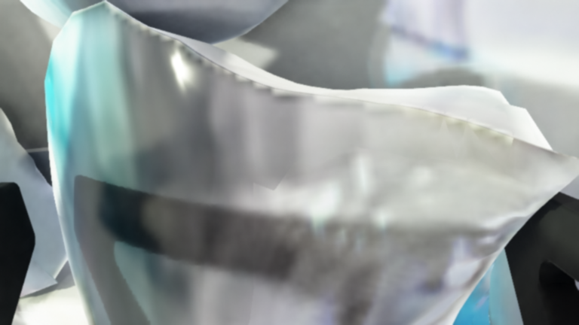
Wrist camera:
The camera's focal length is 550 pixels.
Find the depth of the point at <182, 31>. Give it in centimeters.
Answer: 10.7 cm.
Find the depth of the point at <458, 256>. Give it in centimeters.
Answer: Depth: 9.1 cm.
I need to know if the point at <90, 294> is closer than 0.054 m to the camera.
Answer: No
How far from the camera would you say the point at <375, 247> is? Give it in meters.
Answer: Its depth is about 0.088 m.
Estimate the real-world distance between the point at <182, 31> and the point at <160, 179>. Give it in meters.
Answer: Around 0.031 m.
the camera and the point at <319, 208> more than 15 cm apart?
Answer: No
